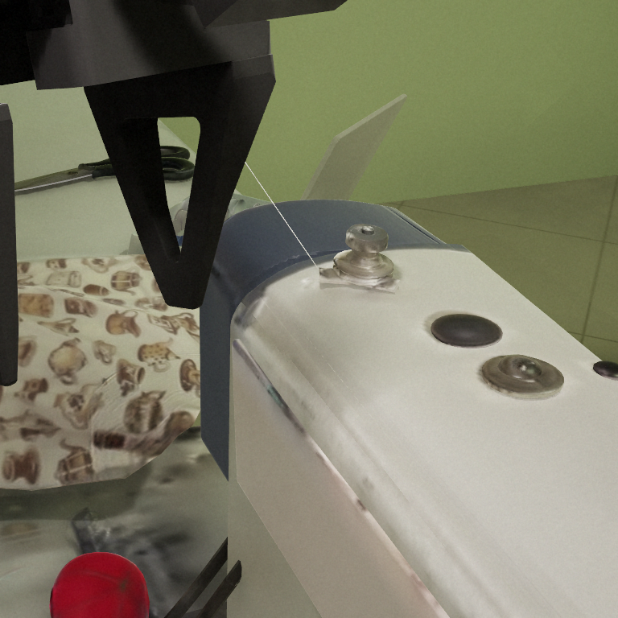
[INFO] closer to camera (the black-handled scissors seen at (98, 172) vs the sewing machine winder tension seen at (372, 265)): sewing machine winder tension
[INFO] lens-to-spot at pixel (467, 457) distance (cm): 31
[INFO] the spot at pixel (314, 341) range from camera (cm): 37
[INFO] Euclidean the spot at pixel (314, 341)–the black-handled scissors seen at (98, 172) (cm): 58
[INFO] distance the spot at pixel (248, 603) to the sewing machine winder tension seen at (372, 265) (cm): 17
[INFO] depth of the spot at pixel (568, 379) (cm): 34
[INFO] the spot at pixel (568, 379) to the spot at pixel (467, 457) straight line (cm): 6
